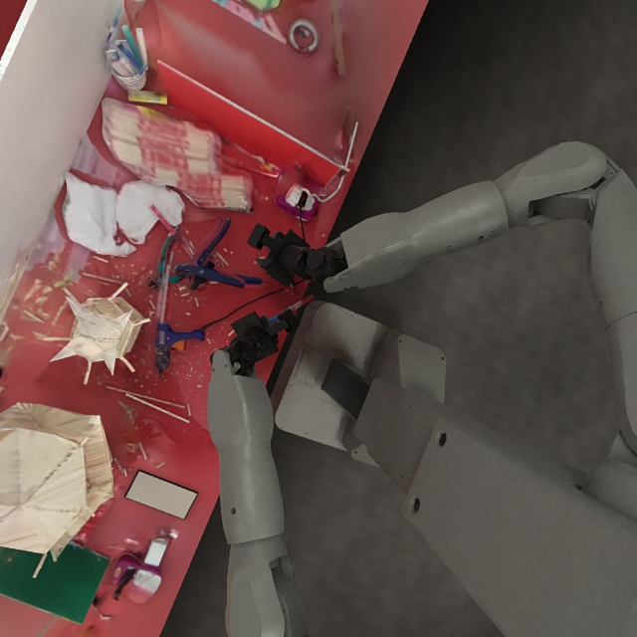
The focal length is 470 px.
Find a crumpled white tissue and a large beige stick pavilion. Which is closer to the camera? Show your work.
Crumpled white tissue: at (80, 211), depth ~ 102.7 cm
Large beige stick pavilion: at (76, 448), depth ~ 85.1 cm
Depths: 85.1 < 102.7
Closer to the camera: large beige stick pavilion
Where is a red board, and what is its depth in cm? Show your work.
Location: (328, 169)
Opposite edges: (162, 79), (337, 179)
Size in the image = sqrt((337 - 162)**2 + (179 - 79)**2) = 202 px
Physical size ~ 42.7 cm
Depth = focal length * physical size / size in the image = 470 * 42.7 / 202 = 99.4 cm
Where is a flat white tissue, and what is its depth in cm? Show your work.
Location: (136, 210)
Opposite edges: (116, 223), (174, 192)
Size in the image = sqrt((174 - 116)**2 + (223 - 192)**2) = 66 px
Physical size ~ 14.6 cm
Depth = focal length * physical size / size in the image = 470 * 14.6 / 66 = 104.0 cm
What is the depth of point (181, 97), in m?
1.024
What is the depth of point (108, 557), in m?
1.118
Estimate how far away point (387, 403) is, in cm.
115.5
